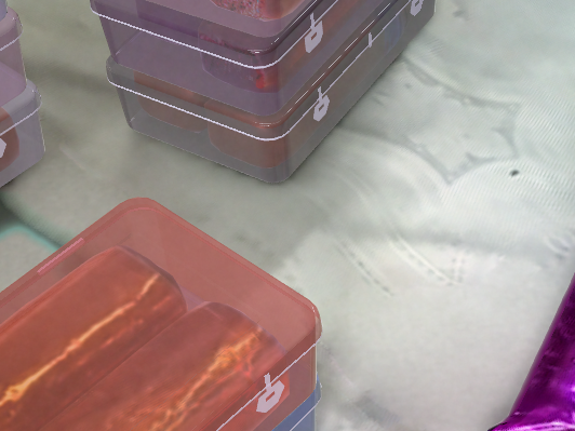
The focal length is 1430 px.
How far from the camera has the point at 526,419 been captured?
53.1cm

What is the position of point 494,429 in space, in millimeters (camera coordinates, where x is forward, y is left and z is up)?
(533, -77, -80)

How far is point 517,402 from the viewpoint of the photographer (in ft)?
1.769

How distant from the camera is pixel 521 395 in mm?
540

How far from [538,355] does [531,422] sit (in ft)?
0.111

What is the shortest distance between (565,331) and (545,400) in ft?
0.119

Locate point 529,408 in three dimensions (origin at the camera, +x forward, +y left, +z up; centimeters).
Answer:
(53.3, -9.0, -7.2)

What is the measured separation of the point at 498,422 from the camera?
0.538 meters

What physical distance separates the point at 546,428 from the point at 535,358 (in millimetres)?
36

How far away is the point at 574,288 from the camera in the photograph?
57.5 centimetres

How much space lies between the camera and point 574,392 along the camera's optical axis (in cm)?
53.4

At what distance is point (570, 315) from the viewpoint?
1.849 feet

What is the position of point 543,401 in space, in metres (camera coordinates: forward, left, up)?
(0.533, -0.095, -0.069)

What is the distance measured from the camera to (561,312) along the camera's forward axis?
1.862 feet

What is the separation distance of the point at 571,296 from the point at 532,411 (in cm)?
6.1

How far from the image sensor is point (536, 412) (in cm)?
53.0
